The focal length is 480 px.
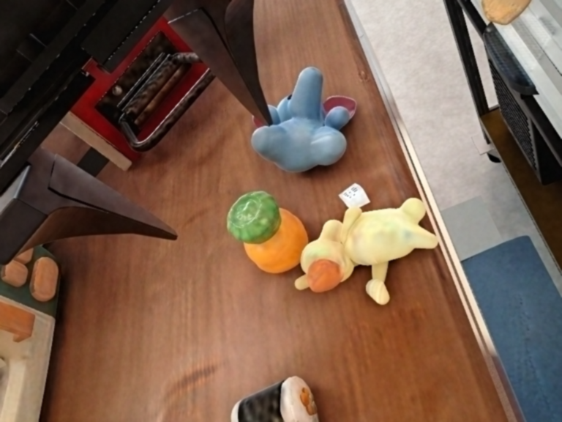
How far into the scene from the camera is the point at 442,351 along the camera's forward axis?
223mm

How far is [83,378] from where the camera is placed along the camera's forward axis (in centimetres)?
32.9

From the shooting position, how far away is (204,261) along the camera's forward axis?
32.7 cm

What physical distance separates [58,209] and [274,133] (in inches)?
6.14

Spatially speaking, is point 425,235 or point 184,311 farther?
point 184,311

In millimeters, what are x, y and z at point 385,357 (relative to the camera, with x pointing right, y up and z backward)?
(51, -71, -234)

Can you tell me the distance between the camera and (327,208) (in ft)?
0.974

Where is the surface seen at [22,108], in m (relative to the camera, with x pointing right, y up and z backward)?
(-0.073, 0.029, -0.136)

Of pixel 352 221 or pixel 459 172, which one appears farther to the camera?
pixel 459 172

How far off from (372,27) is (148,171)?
1151 millimetres

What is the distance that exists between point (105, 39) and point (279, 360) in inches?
7.38

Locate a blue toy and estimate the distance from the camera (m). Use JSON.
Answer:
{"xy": [301, 115], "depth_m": 0.303}

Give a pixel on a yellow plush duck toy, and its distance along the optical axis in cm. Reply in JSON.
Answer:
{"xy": [389, 227], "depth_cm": 24.0}

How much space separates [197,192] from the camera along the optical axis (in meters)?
0.366

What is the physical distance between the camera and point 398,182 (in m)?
0.280

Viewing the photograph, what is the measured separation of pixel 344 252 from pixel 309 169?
0.084 metres

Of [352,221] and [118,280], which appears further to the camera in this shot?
[118,280]

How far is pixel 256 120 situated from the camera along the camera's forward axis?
0.354 m

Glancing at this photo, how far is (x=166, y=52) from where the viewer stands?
0.405 metres
